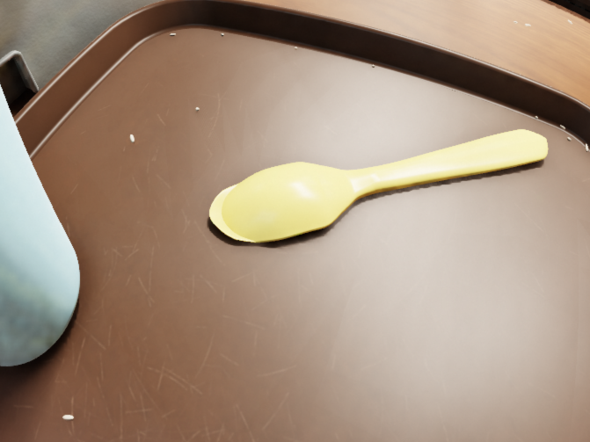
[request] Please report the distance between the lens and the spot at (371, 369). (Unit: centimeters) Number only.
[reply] 12.6
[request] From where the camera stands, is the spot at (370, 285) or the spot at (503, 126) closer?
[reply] spot at (370, 285)
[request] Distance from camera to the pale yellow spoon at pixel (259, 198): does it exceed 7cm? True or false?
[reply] true
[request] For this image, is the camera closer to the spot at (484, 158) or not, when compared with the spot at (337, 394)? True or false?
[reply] false
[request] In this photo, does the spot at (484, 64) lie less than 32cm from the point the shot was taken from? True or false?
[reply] true
